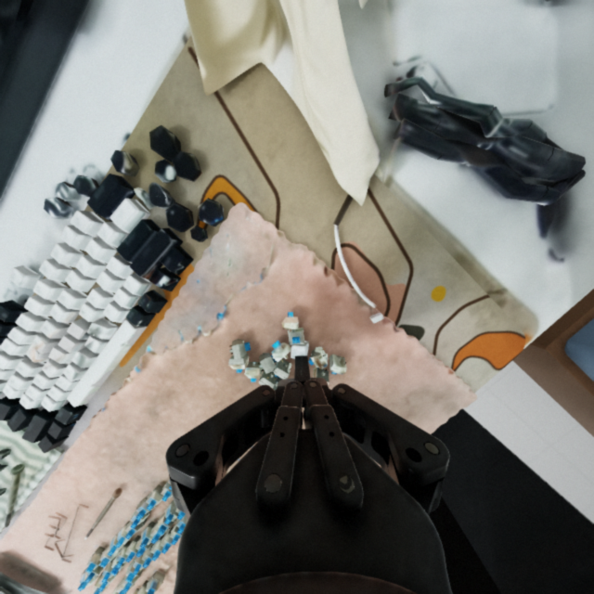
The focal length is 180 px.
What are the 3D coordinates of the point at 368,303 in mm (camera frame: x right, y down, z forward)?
(64, 5, 159)

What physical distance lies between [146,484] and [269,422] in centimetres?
22.5

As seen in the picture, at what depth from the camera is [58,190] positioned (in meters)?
0.144

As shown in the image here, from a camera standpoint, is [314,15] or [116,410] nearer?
[314,15]

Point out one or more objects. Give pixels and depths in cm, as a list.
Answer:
- black keycap (141, 317): 16.0 cm
- beige cloth (329, 86): 8.7 cm
- white keycap (65, 299): 15.9 cm

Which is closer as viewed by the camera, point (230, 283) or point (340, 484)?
point (340, 484)

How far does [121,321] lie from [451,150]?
1.038ft

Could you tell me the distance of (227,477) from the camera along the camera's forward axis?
0.070 meters

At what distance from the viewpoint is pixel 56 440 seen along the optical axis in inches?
7.40

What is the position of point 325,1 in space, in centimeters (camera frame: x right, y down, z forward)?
(1.2, -12.4, 7.4)

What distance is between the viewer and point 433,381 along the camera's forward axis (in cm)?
17.8

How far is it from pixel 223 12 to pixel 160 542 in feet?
1.587

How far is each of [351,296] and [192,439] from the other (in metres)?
0.143

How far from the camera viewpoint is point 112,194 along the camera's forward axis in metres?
0.141

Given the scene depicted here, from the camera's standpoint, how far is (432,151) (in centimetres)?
13.9

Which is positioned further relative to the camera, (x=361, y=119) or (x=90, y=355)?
(x=90, y=355)

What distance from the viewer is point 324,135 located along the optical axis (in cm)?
11.4

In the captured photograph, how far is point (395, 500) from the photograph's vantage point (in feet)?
0.208
